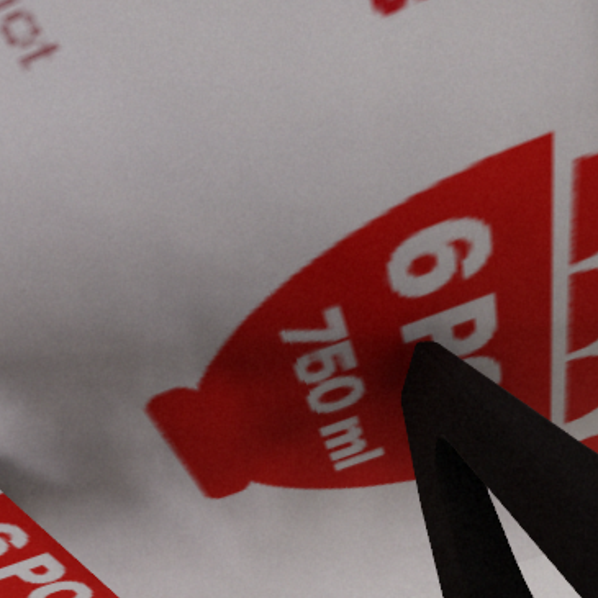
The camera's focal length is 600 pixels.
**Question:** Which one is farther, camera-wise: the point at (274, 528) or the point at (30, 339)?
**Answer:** the point at (274, 528)

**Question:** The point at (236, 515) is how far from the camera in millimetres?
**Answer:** 125 mm

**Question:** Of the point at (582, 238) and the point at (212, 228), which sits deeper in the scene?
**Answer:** the point at (582, 238)

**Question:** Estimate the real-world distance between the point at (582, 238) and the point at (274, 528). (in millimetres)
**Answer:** 82 mm

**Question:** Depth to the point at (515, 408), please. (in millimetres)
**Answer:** 80 mm

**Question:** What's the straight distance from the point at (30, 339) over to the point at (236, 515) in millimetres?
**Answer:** 63 mm

